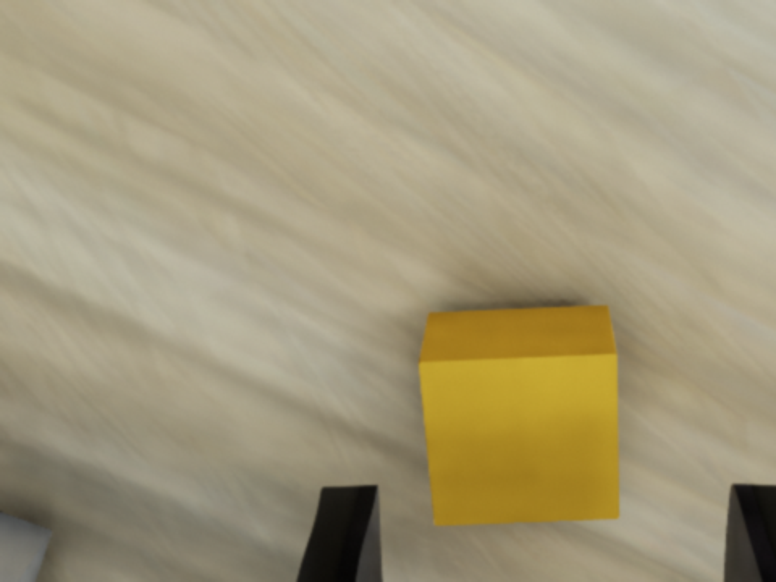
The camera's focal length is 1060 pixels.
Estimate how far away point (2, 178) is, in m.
0.18
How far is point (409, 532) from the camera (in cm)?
21.2
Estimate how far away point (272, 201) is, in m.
0.18
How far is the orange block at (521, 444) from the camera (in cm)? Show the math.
Physical span ≈ 3.7 cm
Edges: (516, 309), (524, 521)
Apparent span = sqrt((524 - 516)^2 + (521 - 309)^2) = 212 px
Distance = focal length * physical span / apparent span = 1060 * 3.7 / 212 = 18.5 cm
